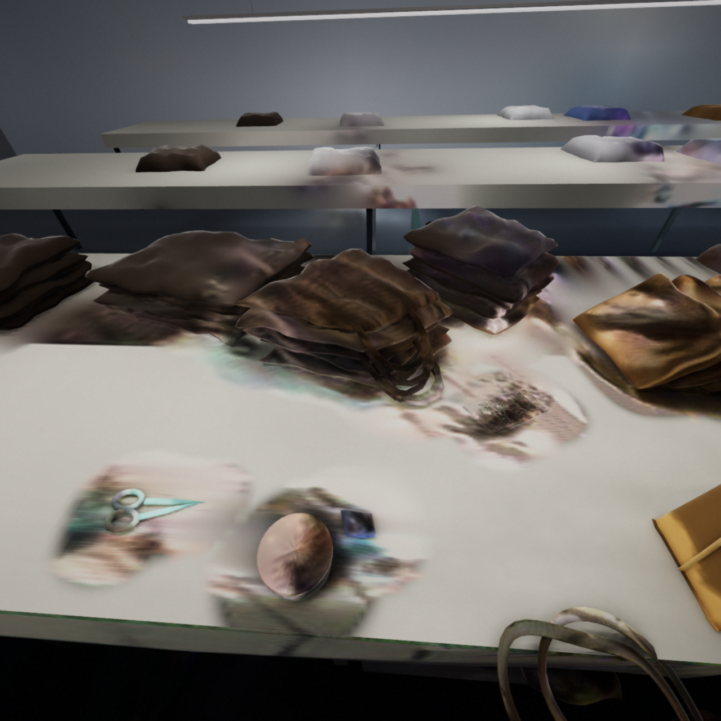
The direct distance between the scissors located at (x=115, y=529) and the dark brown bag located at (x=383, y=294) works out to 67.4 cm.
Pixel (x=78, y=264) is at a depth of 114.6 cm.
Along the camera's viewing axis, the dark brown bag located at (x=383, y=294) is 78.8 cm out.
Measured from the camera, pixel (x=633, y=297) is 89.2 cm away.
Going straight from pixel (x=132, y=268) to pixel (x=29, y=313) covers 38.3 cm.
